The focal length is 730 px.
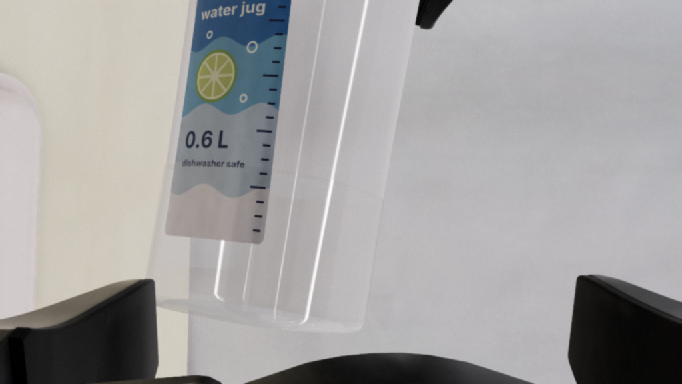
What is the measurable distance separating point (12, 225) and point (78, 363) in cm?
29.8

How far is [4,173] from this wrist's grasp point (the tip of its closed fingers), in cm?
28.4

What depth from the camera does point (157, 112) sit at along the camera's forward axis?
0.58 m

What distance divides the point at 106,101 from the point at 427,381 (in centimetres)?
47.3

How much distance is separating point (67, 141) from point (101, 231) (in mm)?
72

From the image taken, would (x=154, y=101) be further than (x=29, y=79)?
Yes

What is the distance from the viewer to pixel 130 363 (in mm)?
146

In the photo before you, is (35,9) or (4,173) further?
(35,9)

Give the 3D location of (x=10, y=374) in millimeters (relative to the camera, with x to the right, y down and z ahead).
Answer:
(-45, 25, 99)

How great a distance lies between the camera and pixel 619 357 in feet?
0.46

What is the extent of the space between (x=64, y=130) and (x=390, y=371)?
16.84 inches

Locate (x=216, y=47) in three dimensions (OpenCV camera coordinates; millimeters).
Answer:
(-37, -43, 220)

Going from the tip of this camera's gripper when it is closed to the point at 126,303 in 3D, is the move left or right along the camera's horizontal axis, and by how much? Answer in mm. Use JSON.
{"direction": "left", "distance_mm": 47}

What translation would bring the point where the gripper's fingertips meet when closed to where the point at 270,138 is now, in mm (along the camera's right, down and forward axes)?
(-25, -46, 40)

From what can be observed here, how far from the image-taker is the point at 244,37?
215mm

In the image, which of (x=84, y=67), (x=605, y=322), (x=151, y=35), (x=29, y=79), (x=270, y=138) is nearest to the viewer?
(x=605, y=322)

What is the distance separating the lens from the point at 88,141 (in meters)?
0.49

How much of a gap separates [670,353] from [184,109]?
0.510 ft

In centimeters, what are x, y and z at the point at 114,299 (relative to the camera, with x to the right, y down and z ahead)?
(-4.3, 2.0, 13.9)

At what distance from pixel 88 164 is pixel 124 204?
5.4cm

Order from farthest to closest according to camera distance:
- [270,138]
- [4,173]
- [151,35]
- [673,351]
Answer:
1. [151,35]
2. [4,173]
3. [270,138]
4. [673,351]

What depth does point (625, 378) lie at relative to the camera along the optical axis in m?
0.14

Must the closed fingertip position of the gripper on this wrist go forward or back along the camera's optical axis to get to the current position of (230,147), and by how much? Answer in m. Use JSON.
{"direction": "forward", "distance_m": 0.044}

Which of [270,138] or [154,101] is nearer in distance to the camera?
[270,138]

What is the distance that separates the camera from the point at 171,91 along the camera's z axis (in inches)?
23.78

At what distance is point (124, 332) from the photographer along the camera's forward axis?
0.14 metres

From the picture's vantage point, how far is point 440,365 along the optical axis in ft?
0.25
